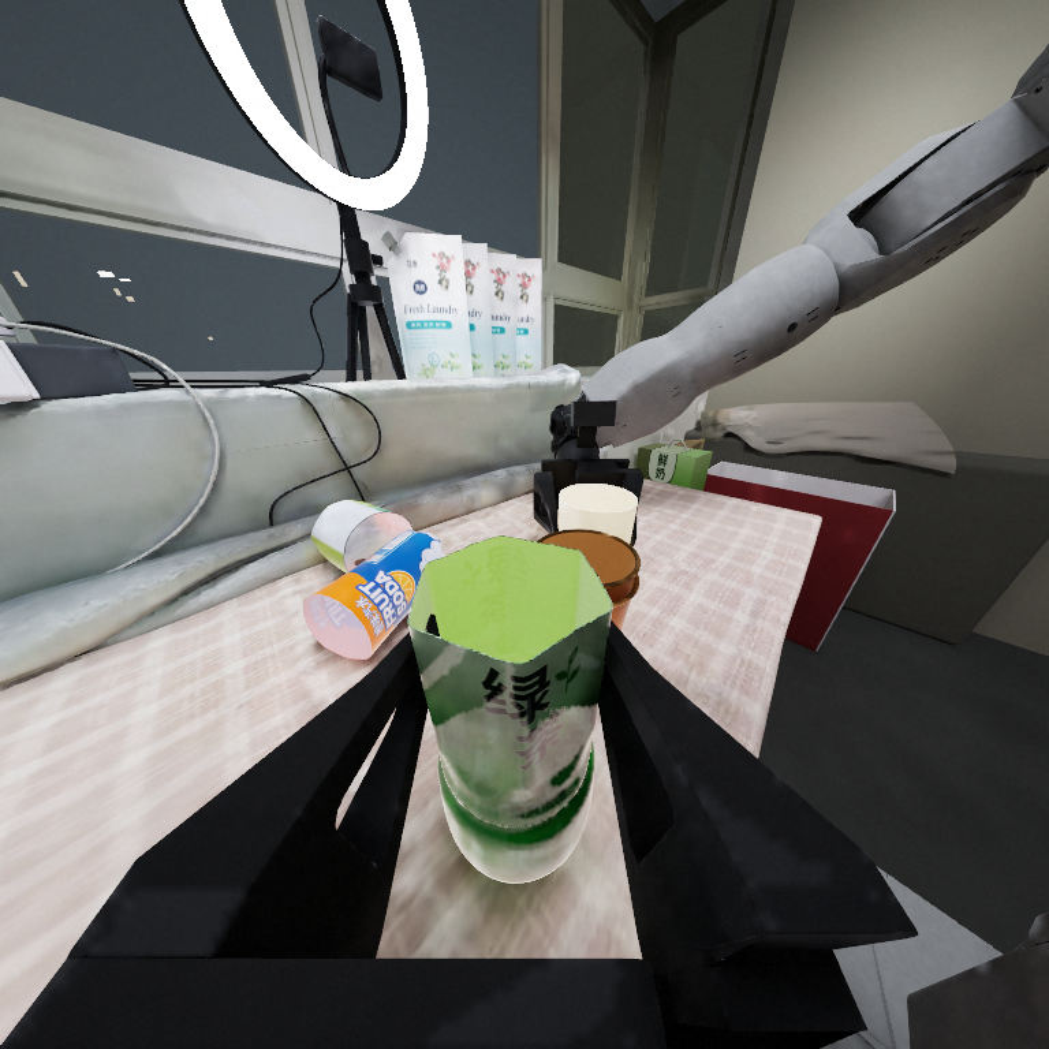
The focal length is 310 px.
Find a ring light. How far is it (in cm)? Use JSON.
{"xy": [339, 60], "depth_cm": 35.1}
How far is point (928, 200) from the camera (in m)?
0.299
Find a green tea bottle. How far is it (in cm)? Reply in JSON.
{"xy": [518, 749], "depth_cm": 8.4}
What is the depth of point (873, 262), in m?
0.319
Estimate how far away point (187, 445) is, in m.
0.308
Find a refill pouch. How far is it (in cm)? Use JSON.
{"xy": [413, 272], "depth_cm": 52.7}
